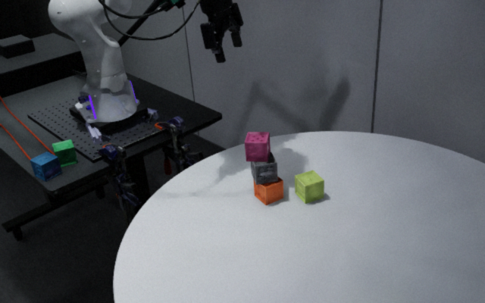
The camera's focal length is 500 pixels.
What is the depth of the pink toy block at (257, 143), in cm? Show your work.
Actual size ≈ 7.5 cm
Edge pixels: (257, 131), (257, 161)
Size in the image = 161 - 131 = 30 px
Distance = focal length * actual size / size in the image = 500 * 7.5 / 30 = 125.0 cm
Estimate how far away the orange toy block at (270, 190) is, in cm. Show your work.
Actual size ≈ 7.4 cm
Edge pixels: (254, 192), (283, 189)
Size in the image = sqrt((283 - 254)^2 + (192 - 189)^2) = 29 px
Distance = focal length * actual size / size in the image = 500 * 7.4 / 29 = 127.6 cm
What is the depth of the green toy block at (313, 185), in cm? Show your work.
Actual size ≈ 8.2 cm
Edge pixels: (294, 191), (324, 182)
Size in the image = sqrt((324 - 294)^2 + (191 - 182)^2) = 31 px
Distance = focal length * actual size / size in the image = 500 * 8.2 / 31 = 132.3 cm
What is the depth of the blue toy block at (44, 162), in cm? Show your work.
Actual size ≈ 7.5 cm
Edge pixels: (40, 154), (52, 178)
Size in the image = sqrt((52 - 40)^2 + (178 - 154)^2) = 27 px
Distance = focal length * actual size / size in the image = 500 * 7.5 / 27 = 138.9 cm
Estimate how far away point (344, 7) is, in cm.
196.1
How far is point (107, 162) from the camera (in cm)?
142.7
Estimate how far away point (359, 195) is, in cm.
124.6
